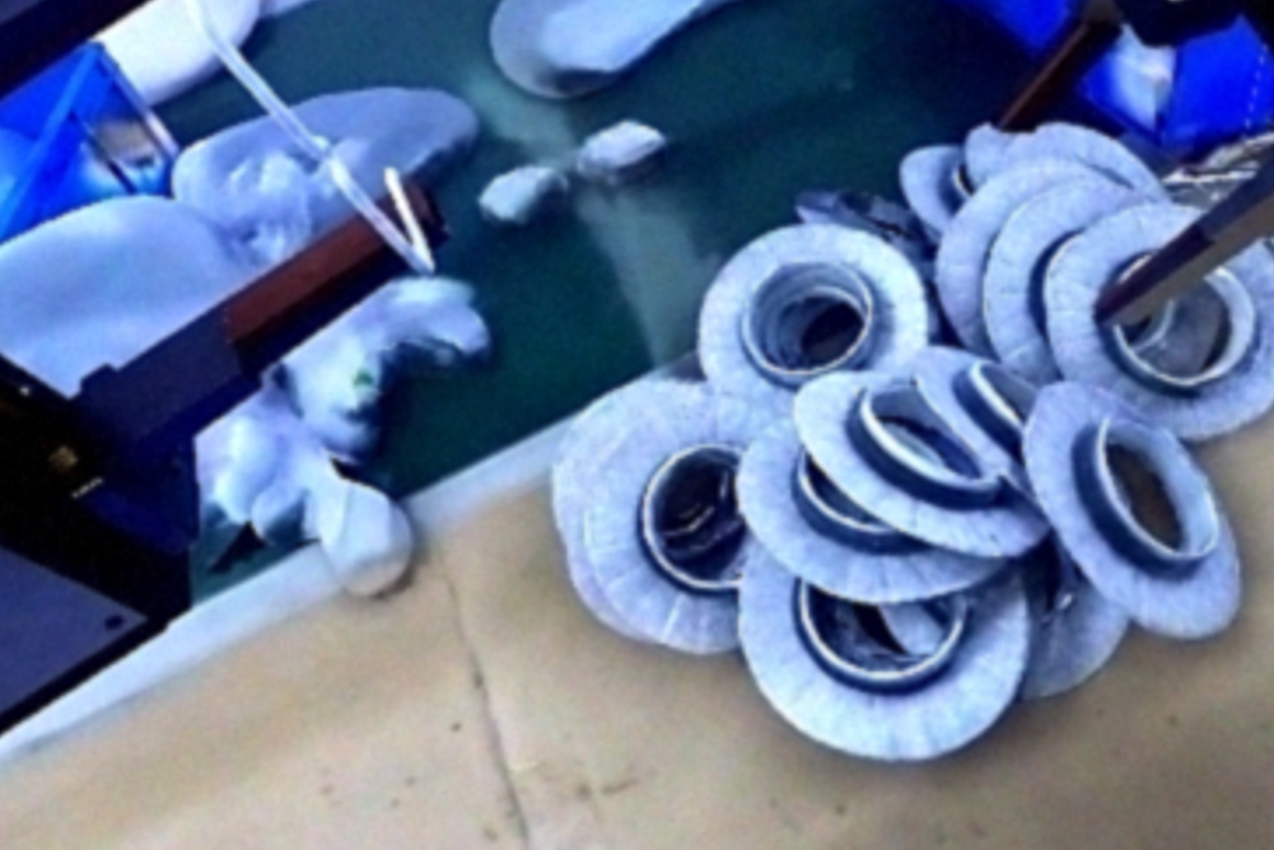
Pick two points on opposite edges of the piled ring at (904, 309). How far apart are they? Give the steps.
True span ~ 12.6 cm
Opposite edges: (698, 346), (923, 281)
Span in pixels = sqrt((923 - 698)**2 + (346 - 281)**2) = 234 px
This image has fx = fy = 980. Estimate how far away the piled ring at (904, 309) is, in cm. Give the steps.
Depth = focal length * true span / span in pixels = 980 * 12.6 / 234 = 52.8 cm
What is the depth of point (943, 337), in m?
0.556
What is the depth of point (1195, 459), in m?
0.495
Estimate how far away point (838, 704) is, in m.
0.413
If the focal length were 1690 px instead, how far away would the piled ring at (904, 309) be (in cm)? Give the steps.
Depth = focal length * true span / span in pixels = 1690 * 12.6 / 234 = 91.0 cm
